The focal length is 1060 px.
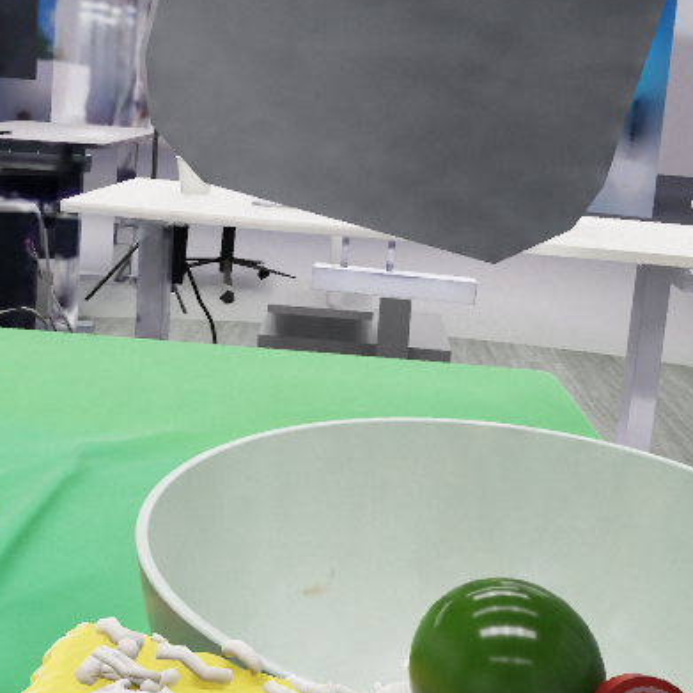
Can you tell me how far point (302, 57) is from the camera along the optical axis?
1.50 inches

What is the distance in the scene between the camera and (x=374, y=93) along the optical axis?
0.038 m

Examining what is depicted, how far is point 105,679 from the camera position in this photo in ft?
0.277

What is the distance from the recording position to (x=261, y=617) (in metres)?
0.368

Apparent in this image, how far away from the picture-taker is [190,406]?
2.457 feet

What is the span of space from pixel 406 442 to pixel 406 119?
0.366 m

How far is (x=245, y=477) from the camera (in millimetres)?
366

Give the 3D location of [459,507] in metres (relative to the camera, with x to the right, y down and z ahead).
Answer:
(0.042, 0.059, 0.404)

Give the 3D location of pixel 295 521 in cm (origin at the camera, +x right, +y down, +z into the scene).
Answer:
(-1.8, 6.1, 38.3)

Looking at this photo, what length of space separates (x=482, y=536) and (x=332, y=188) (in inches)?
14.79

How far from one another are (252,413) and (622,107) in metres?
0.712

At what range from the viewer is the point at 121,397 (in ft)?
2.474

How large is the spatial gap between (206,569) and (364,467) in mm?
76

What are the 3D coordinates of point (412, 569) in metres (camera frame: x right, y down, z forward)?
(0.024, 0.081, 0.401)

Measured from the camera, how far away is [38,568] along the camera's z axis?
49.6 centimetres

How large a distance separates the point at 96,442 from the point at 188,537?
1.105 ft

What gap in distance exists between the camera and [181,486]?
1.094 feet

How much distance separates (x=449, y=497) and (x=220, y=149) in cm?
37.3
